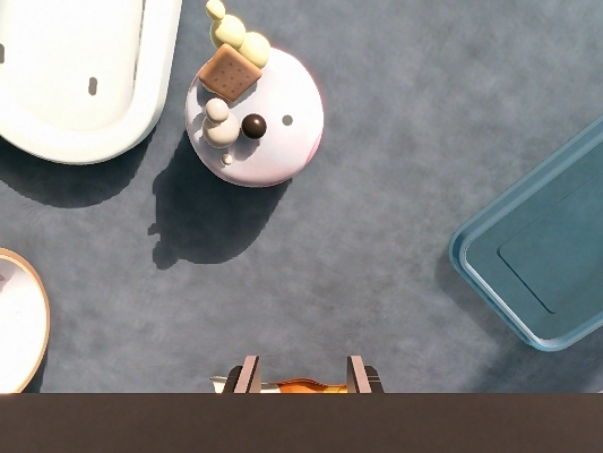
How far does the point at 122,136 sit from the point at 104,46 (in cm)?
4.5

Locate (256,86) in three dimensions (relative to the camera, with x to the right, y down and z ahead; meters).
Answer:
(-0.020, -0.062, 0.178)

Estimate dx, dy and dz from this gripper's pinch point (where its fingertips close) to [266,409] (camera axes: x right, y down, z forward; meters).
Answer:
(-0.006, -0.054, -0.156)

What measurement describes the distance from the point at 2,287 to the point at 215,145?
0.617 feet

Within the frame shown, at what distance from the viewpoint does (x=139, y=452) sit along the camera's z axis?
0.045m

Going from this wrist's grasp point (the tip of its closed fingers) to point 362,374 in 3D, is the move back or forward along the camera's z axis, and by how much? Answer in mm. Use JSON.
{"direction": "back", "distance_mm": 19}

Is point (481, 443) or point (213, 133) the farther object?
point (213, 133)

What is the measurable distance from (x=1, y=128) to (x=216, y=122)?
0.125 metres

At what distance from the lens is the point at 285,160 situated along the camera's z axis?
0.623ft

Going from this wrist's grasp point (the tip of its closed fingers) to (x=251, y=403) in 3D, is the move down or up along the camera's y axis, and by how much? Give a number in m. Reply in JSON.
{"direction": "up", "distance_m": 0.054}

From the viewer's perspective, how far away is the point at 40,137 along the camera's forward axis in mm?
211

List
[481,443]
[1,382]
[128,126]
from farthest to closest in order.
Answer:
[1,382], [128,126], [481,443]

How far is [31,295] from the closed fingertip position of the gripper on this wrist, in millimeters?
184

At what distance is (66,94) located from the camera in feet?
0.700

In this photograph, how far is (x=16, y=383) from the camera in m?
0.238

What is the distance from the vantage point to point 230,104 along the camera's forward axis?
0.181 meters

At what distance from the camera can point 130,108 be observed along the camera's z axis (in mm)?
203

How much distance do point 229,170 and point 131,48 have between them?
0.267 feet

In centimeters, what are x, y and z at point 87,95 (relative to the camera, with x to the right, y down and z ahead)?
(-11.2, -6.8, 21.3)

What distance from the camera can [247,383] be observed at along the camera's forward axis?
0.183 meters

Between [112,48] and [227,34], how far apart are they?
7.9 cm

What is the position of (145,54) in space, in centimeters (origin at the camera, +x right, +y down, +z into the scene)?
(-7.4, -8.1, 19.3)

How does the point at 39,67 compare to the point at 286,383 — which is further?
the point at 286,383

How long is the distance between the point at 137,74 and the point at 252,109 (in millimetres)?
63

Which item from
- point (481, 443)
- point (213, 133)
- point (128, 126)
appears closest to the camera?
point (481, 443)

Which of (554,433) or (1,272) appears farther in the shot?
(1,272)

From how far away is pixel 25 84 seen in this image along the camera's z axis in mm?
212
